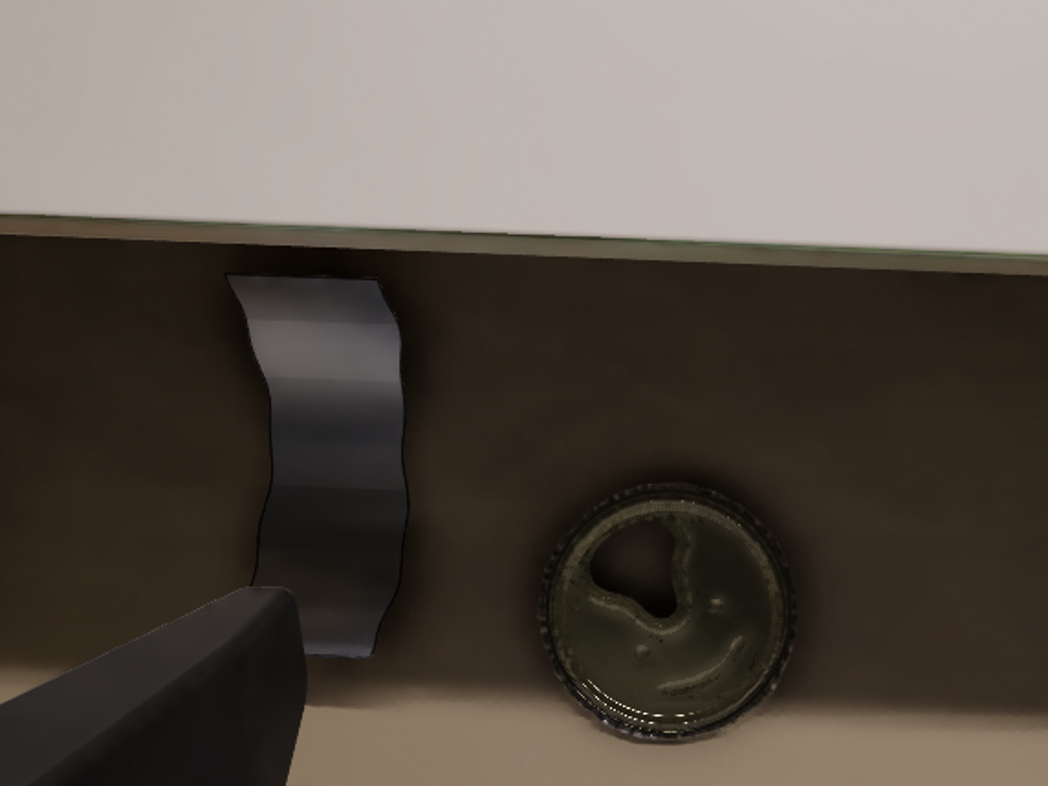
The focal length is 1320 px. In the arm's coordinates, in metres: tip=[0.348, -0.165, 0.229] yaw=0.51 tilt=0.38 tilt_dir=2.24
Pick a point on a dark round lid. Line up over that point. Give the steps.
Dark round lid: pixel (605, 651)
Spot straight below the gripper: (763, 530)
Gap right in the image ≈ -0.033 m
Gap up in the image ≈ -0.025 m
Image right, in the arm's axes = (cos(yaw), sin(yaw)) = (cos(0.51), sin(0.51)) = (0.873, 0.488)
Image up, in the arm's axes = (-sin(yaw), cos(yaw)) = (-0.488, 0.873)
Move = gap right × image right + gap up × image up = -0.033 × (0.873, 0.488) + (-0.025) × (-0.488, 0.873) = (-0.017, -0.038) m
Goal = tip + move = (0.348, -0.165) + (-0.017, -0.038) = (0.331, -0.203) m
Distance to move = √((-0.017)² + (-0.038)²) = 0.042 m
Lined up before moving (within 0.02 m)? 0.042 ≥ 0.02, so no
